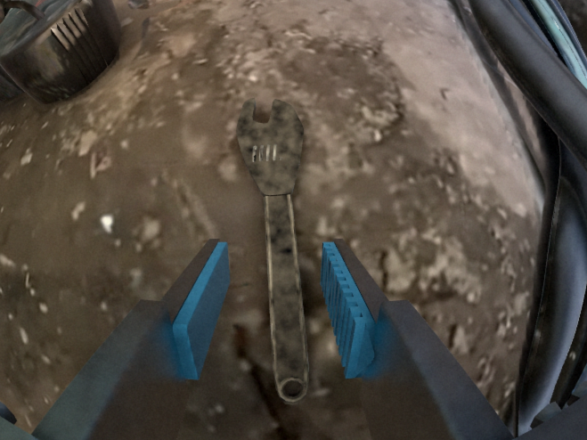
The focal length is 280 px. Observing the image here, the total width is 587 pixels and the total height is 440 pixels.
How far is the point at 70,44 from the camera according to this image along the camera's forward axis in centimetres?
11.9

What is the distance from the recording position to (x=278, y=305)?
0.130 m

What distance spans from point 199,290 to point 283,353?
0.266ft

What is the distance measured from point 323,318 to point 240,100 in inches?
5.24

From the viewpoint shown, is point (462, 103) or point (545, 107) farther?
point (462, 103)

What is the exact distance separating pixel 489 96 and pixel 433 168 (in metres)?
0.100

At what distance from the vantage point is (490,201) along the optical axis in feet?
0.505

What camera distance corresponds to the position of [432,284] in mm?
141

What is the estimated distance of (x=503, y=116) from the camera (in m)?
0.171

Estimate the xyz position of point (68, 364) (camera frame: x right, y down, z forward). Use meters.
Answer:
(-0.137, 0.090, 0.119)

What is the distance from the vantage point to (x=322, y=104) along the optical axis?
162 mm

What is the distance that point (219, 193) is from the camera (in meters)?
0.146

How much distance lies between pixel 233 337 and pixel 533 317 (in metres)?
0.195

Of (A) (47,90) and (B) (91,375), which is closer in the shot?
(B) (91,375)

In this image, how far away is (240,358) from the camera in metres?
0.129

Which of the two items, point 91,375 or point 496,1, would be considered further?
point 496,1

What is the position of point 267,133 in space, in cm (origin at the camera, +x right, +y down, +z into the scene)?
(-1.3, -4.6, 14.5)
